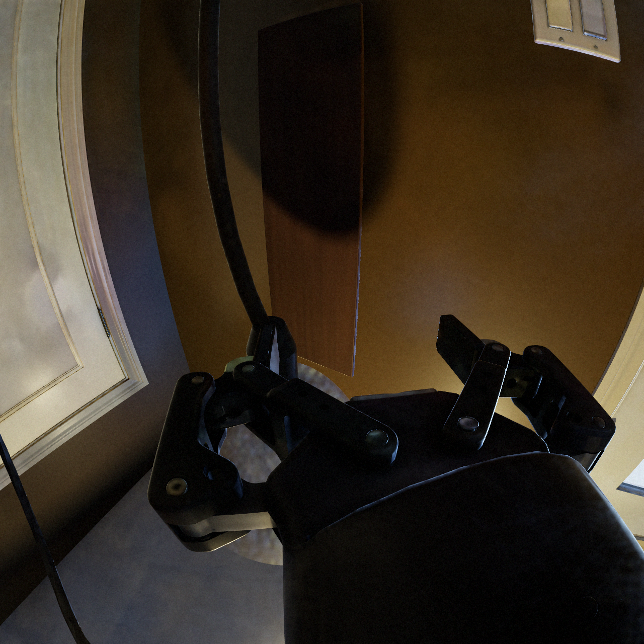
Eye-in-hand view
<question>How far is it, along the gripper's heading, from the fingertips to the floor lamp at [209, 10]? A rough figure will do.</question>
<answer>~8 centimetres.</answer>
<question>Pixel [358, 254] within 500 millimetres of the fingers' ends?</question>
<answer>Yes.</answer>
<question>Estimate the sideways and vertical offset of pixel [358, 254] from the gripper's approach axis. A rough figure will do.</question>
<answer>Right 7 centimetres, down 4 centimetres.</answer>
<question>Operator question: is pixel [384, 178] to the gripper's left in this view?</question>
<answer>No.</answer>
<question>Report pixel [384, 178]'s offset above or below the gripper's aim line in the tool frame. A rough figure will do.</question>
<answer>Up 9 centimetres.</answer>
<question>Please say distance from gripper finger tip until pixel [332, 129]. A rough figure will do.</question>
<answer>~38 centimetres.</answer>
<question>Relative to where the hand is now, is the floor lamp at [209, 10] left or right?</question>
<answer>Left.</answer>
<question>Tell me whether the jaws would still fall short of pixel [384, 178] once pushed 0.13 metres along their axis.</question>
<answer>Yes.</answer>
